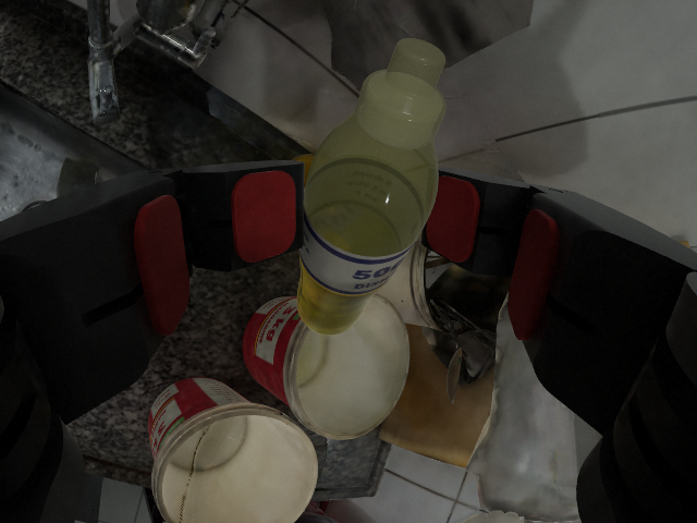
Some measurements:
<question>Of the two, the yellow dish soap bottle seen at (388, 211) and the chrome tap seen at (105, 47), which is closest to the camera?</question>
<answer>the yellow dish soap bottle</answer>
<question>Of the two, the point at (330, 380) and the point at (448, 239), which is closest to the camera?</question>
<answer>the point at (448, 239)</answer>
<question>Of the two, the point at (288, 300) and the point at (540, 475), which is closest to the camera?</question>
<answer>the point at (540, 475)</answer>
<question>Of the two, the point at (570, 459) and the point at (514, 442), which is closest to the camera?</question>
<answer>the point at (570, 459)</answer>
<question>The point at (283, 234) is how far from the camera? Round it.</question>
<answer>13 centimetres</answer>
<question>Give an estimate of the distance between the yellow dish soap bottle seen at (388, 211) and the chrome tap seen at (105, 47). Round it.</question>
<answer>26 centimetres</answer>
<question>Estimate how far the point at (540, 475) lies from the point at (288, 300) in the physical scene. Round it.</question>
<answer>37 centimetres</answer>
